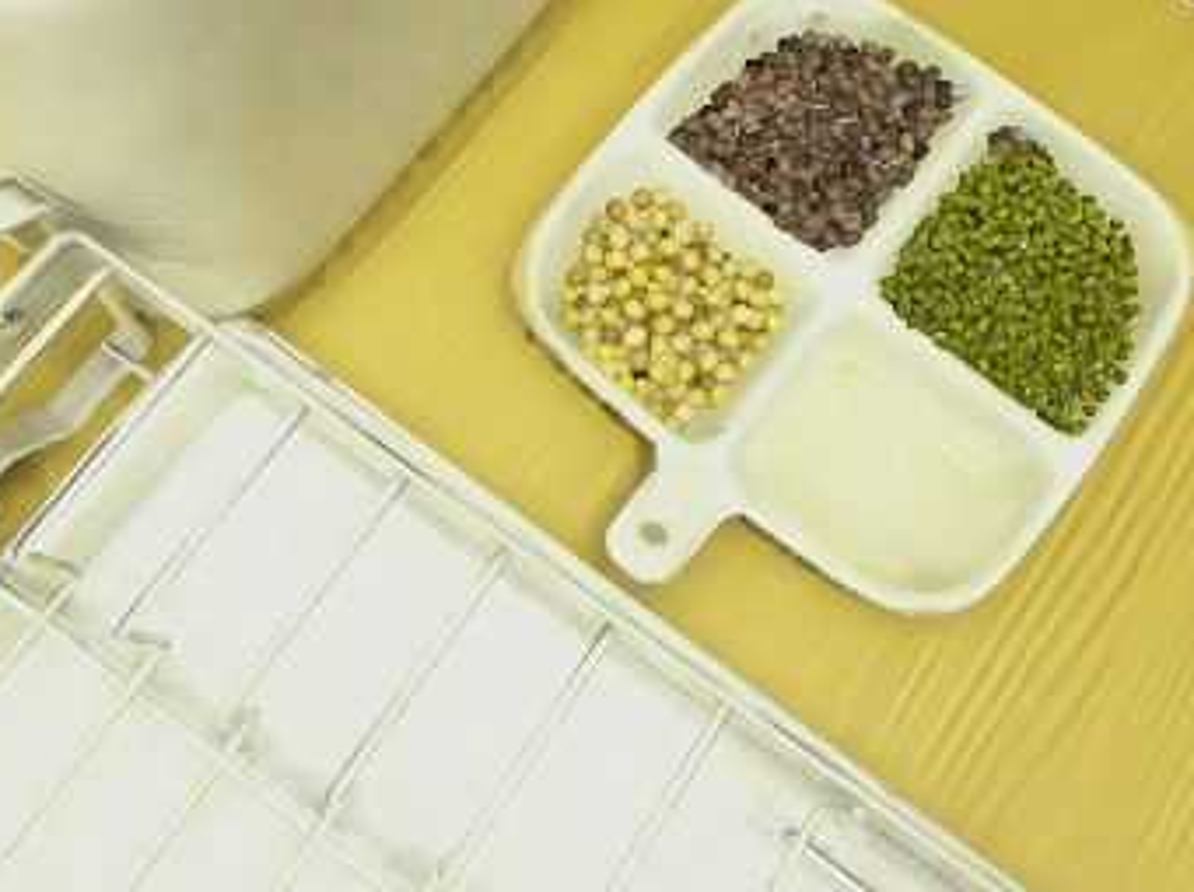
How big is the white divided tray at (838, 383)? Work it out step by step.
Physical span ≈ 16.5 cm
Edge pixels: (585, 162), (1064, 503)
Apparent span = √((1064 - 585)² + (503 - 162)²) = 588 px
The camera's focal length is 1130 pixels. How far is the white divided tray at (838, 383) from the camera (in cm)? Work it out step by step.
Depth = focal length · physical span / apparent span = 1130 · 16.5 / 588 = 31.7 cm
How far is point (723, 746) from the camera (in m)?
0.296
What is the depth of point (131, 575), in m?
0.301
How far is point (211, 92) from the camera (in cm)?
22.5
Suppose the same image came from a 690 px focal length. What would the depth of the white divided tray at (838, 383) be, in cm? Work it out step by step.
Depth = focal length · physical span / apparent span = 690 · 16.5 / 588 = 19.4 cm
